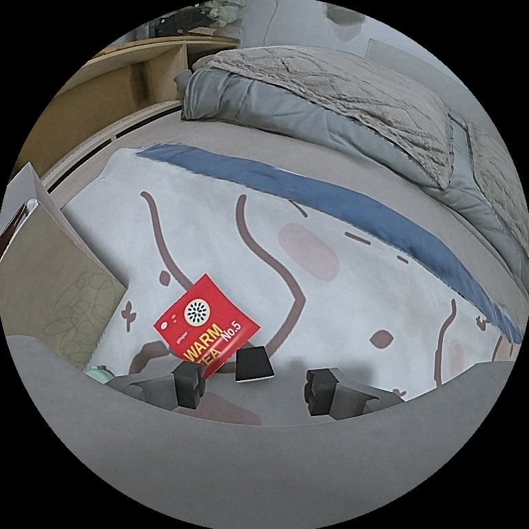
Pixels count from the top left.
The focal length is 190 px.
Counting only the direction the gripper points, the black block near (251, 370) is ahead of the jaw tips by 1.2 inches.
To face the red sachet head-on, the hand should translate 2.2 inches to the left and 0.6 inches up.
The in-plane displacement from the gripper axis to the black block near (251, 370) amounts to 0.2 inches to the left and 0.5 inches down.
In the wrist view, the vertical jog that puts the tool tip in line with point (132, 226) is 4.3 inches up.
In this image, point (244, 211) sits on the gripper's left.
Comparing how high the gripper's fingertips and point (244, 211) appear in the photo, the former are lower.
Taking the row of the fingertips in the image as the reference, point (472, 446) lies below it.
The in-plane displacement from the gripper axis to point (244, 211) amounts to 0.6 inches to the left and 4.7 inches up.
